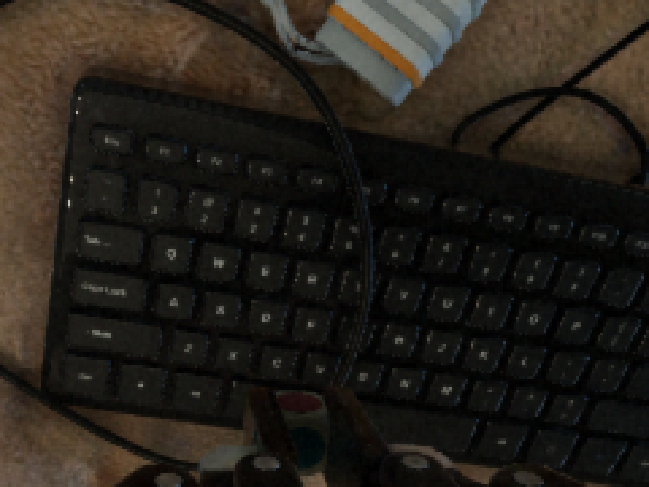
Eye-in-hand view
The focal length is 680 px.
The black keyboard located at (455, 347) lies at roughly 29.9 centimetres from the camera.
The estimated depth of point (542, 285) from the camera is 29.9 centimetres.
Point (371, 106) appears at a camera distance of 28.8 centimetres.
